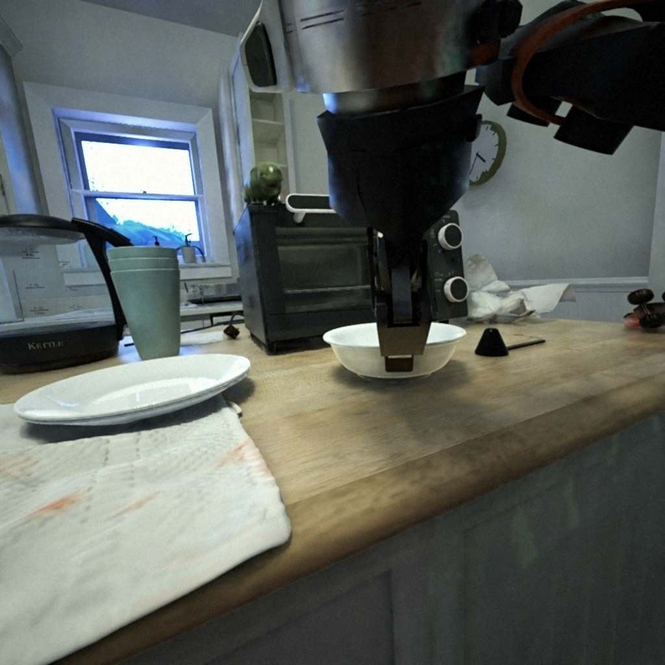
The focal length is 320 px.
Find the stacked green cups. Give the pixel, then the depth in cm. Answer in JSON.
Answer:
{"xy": [151, 336], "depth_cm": 45.0}

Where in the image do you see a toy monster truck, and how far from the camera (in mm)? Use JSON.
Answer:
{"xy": [653, 312], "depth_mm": 426}

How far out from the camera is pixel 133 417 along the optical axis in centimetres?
21.0

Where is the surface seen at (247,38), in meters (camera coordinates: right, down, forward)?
(-0.043, -0.148, 0.159)

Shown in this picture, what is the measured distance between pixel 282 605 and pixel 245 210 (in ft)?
1.409

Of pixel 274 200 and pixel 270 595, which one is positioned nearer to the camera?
pixel 270 595

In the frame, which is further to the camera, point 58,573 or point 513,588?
point 513,588

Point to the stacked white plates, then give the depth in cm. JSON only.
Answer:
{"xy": [150, 412], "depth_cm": 21.0}

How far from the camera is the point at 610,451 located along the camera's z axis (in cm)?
28.2

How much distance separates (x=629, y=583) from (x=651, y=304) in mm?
341

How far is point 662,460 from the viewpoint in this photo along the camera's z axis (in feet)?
1.104

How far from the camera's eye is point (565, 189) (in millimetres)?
1422

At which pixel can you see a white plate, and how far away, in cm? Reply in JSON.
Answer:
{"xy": [97, 384], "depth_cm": 30.0}

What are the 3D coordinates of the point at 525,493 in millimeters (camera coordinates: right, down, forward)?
(144, 121, 236)

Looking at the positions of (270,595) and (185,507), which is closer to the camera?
(185,507)

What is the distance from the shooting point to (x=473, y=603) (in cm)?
23.0

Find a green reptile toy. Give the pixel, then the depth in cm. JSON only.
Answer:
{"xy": [263, 176], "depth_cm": 39.6}

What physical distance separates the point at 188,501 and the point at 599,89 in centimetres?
21.1

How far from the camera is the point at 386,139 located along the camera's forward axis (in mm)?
129

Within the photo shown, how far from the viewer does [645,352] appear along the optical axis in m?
0.331

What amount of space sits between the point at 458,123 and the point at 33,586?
9.05 inches

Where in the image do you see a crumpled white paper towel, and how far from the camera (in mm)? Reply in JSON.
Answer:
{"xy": [545, 296], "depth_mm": 576}

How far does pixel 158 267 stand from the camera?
0.439m
